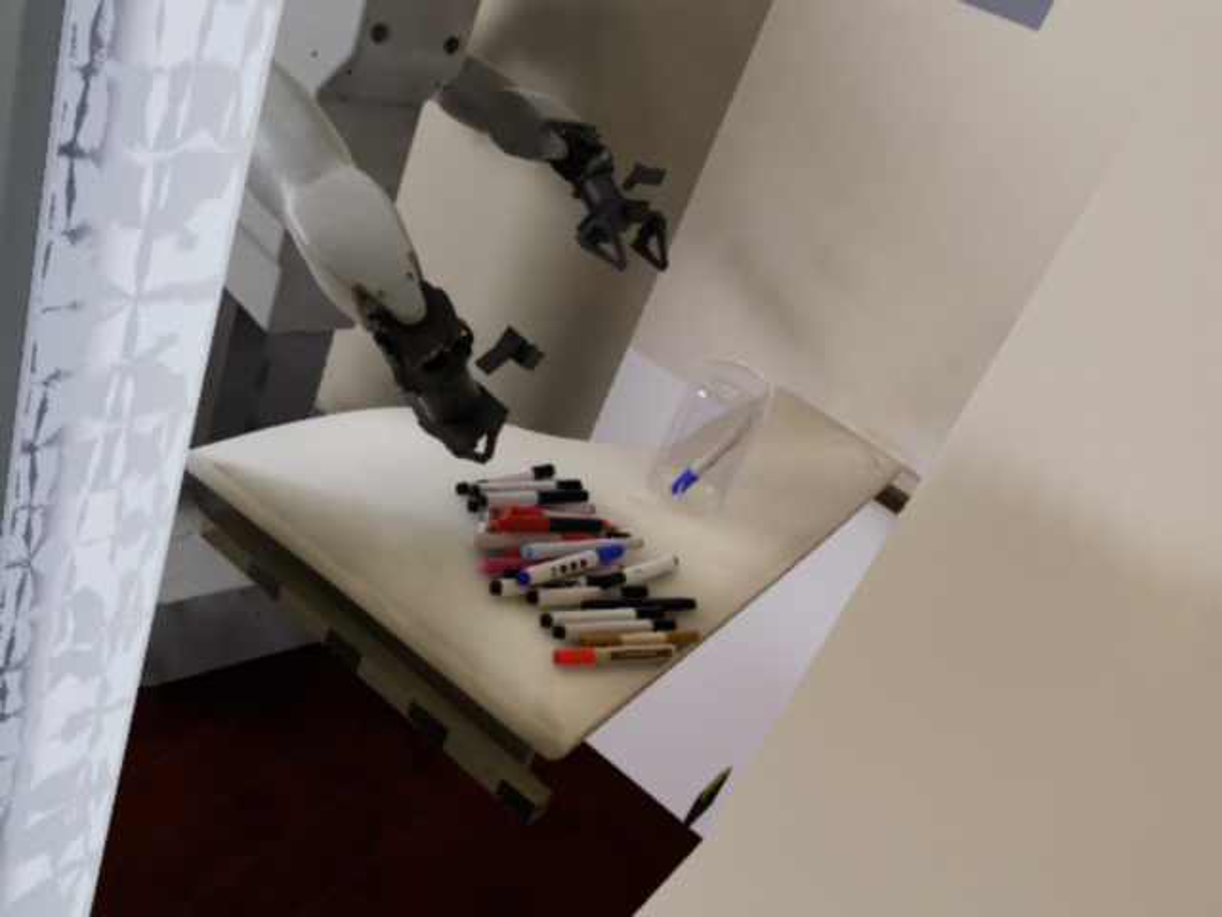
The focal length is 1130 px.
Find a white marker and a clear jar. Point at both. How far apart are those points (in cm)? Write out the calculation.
White marker: at (619, 614), depth ≈ 112.8 cm
Clear jar: at (739, 404), depth ≈ 128.3 cm
Difference in the image plane ≈ 25.6 cm
Depth difference = 128.3 − 112.8 = 15.5 cm
Straight-line distance = √(difference in the image plane² + depth difference²) = √(25.6² + 15.5²) = 29.9 cm
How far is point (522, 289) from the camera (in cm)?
207.1
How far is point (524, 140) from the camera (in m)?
1.702
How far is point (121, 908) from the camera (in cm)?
163.4
